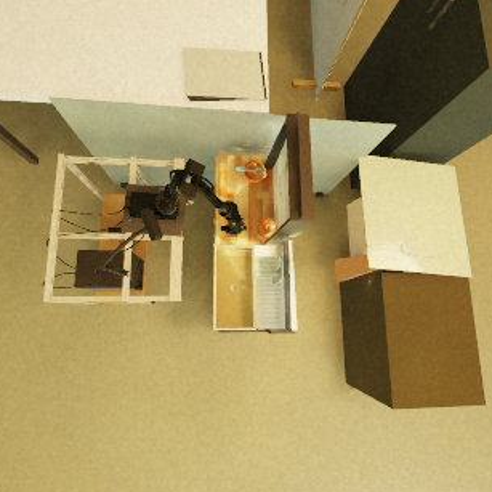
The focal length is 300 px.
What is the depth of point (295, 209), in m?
0.90
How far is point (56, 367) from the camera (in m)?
1.57
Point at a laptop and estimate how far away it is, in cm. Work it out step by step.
Location: (225, 76)
Edge pixels: (184, 73), (264, 73)
Apparent size = 264 - 184 = 80 px
Actual size ≈ 30.8 cm
Distance = focal length · actual size / apparent size = 300 · 30.8 / 80 = 115.5 cm
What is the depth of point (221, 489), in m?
1.56
